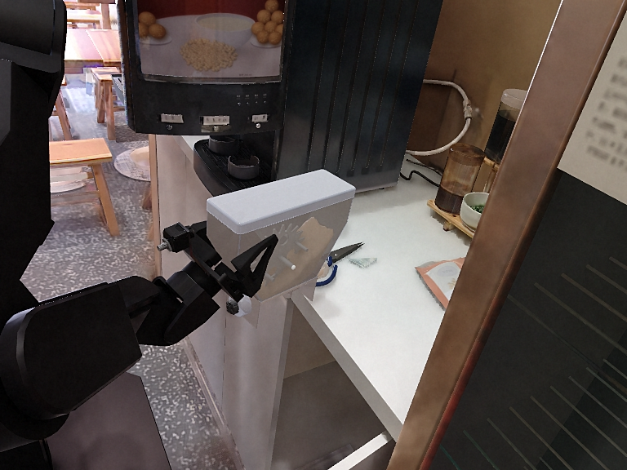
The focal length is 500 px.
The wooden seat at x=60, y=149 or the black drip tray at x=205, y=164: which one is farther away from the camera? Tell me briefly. The wooden seat, it's more distant.
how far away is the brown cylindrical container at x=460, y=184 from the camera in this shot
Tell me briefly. Around 1121 mm.
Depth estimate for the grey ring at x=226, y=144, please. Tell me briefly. Looks like 1201 mm.
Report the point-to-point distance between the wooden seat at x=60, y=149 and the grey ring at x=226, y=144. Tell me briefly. 1508 mm or so.
